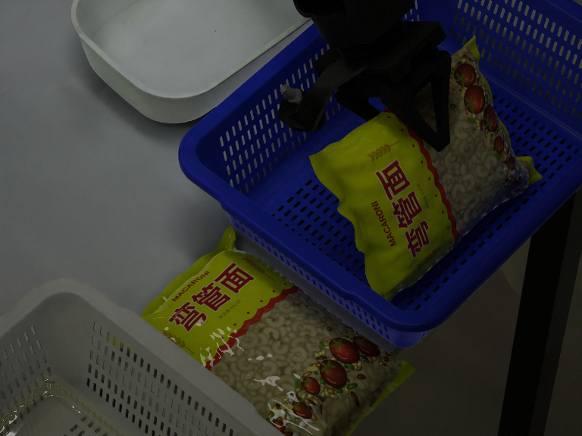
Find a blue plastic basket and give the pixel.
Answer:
[306, 261]

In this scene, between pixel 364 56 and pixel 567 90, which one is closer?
pixel 364 56

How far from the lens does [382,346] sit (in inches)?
67.39

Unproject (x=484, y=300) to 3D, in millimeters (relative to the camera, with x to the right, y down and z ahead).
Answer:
(242, 103, 2619)

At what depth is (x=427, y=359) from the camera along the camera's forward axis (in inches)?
101.16

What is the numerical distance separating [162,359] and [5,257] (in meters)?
0.242

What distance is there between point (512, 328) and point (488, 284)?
0.234 ft

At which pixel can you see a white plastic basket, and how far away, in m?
[65, 327], 1.637 m

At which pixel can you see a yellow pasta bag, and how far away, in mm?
(398, 203), 1677 mm

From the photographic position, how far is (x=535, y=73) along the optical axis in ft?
6.013

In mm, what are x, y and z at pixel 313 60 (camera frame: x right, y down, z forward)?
(19, -133, 1772)

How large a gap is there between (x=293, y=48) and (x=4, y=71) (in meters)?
0.286

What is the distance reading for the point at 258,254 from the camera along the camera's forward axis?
1.764 meters

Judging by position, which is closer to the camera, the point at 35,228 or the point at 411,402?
the point at 35,228

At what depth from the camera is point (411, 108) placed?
165.8cm

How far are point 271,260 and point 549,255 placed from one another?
0.420 m

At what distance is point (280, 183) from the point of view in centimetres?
179.8

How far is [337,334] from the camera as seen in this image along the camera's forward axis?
5.471 ft

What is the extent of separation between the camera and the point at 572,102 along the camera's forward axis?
1820mm

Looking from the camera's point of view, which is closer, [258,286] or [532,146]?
[258,286]
